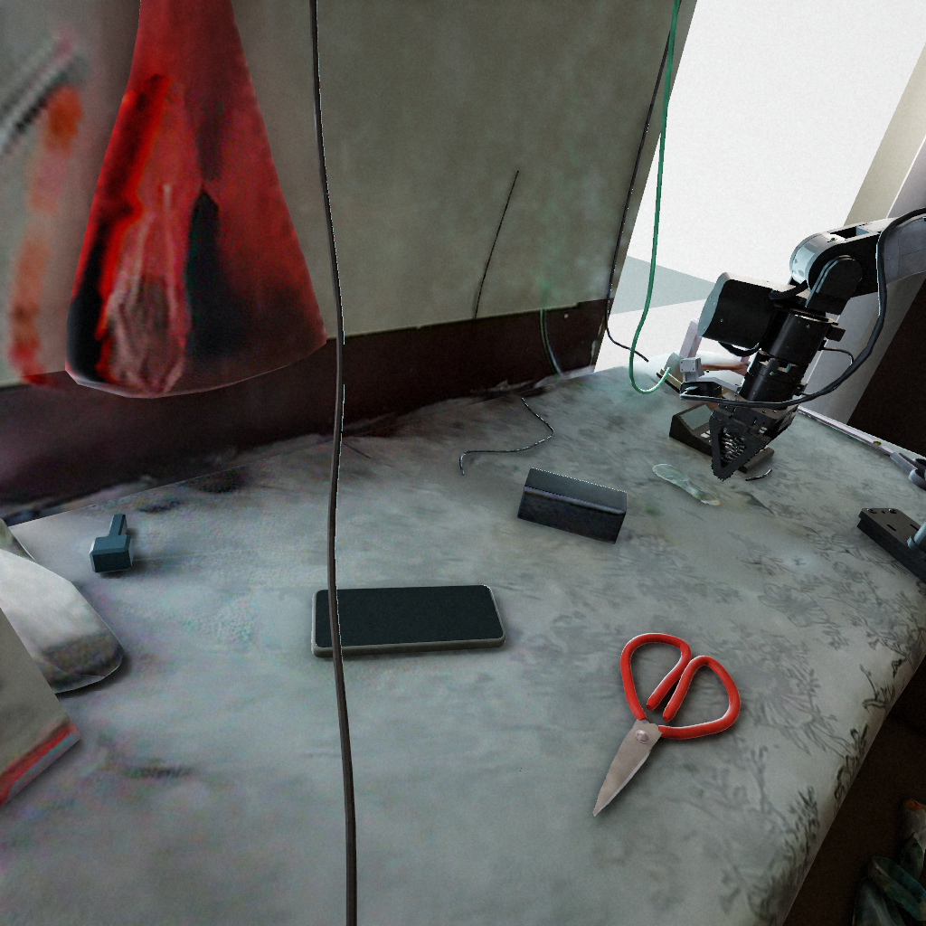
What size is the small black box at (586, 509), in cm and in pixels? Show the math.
Real size ~ 12.3 cm
Endpoints: (522, 492), (623, 519)
Size in the image = sqrt((623 - 522)**2 + (519 - 492)**2) = 105 px
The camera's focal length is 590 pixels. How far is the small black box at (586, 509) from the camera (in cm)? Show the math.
Depth = focal length * real size / size in the image = 590 * 12.3 / 105 = 69.1 cm
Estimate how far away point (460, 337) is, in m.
0.94
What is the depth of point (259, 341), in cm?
63.1
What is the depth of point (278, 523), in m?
0.66
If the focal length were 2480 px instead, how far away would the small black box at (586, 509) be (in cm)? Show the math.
Depth = focal length * real size / size in the image = 2480 * 12.3 / 105 = 290.5 cm
